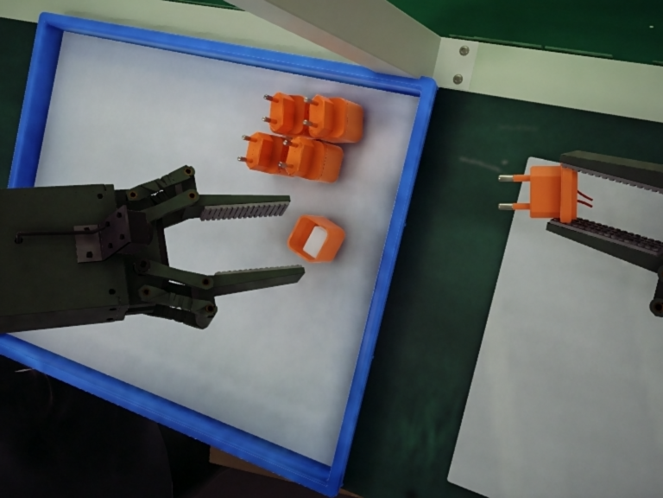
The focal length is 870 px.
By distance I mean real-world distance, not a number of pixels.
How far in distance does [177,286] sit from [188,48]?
0.267m

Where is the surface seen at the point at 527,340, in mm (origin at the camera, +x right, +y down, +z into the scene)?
(155, 72, 683)

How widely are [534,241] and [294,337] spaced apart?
228 mm

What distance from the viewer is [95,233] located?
23.72 inches

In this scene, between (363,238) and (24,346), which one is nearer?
(363,238)

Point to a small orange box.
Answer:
[325, 239]

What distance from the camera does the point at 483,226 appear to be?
70.3 cm

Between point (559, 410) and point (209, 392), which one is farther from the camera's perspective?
point (209, 392)

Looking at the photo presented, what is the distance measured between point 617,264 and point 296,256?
273mm

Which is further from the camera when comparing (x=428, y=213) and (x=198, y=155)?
(x=198, y=155)

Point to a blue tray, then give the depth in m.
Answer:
(178, 413), 0.816 m

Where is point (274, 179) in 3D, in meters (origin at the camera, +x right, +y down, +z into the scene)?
(-0.051, -0.063, 0.779)

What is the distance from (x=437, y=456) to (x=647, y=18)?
1.256 feet

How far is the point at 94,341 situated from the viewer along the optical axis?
87.2 centimetres

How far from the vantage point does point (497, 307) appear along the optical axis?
694mm

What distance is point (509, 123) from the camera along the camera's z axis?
0.694 metres

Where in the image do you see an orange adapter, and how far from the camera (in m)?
(328,115), 0.701 m

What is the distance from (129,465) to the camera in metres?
1.272

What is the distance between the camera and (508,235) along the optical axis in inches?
27.33

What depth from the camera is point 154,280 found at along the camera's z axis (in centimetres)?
61.4
